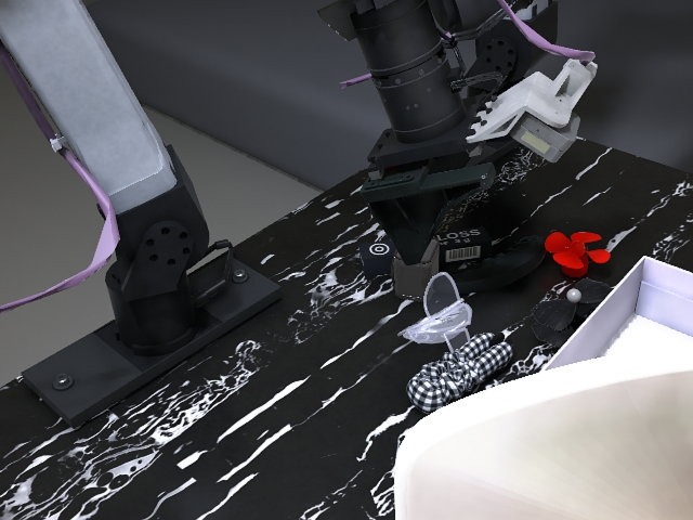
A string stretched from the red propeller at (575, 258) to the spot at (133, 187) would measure 380 mm.
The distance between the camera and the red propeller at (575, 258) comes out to 731 mm.
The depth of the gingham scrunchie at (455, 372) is 626 mm.
